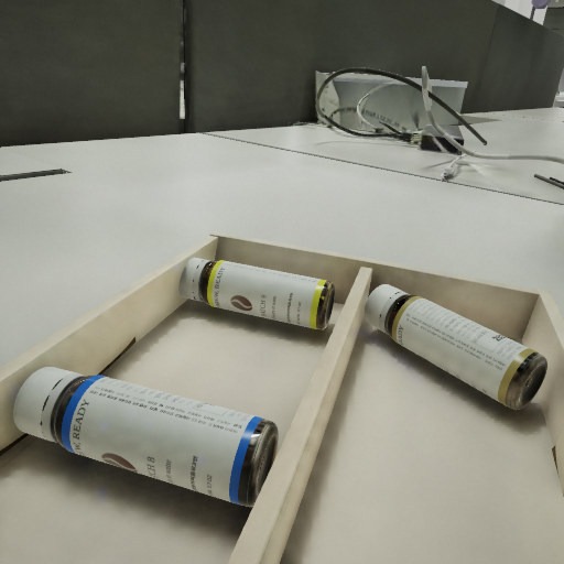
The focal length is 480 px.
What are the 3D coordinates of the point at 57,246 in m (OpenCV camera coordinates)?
(-0.147, -0.024, 0.318)

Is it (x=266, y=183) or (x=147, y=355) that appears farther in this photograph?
(x=266, y=183)

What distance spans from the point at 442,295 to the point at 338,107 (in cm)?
99.4

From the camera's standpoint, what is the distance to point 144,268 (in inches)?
11.64

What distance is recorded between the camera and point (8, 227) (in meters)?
0.344

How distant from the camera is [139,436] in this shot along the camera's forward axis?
0.134 m

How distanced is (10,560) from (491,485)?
13.9 centimetres

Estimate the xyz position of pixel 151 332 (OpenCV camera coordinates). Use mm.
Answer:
(-61, 23, 225)

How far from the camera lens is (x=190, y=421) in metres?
0.135

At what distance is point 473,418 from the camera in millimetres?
185

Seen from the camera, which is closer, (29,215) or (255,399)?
(255,399)

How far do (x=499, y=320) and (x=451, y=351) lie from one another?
63 mm

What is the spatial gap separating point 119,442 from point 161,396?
1.7 cm

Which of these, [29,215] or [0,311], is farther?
[29,215]

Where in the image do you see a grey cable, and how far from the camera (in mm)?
(448, 137), 614 mm

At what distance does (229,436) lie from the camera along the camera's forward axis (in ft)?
0.430

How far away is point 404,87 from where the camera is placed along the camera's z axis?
1384 mm

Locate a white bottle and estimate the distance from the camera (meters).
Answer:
[486, 356], 0.186 meters

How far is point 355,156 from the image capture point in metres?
0.739
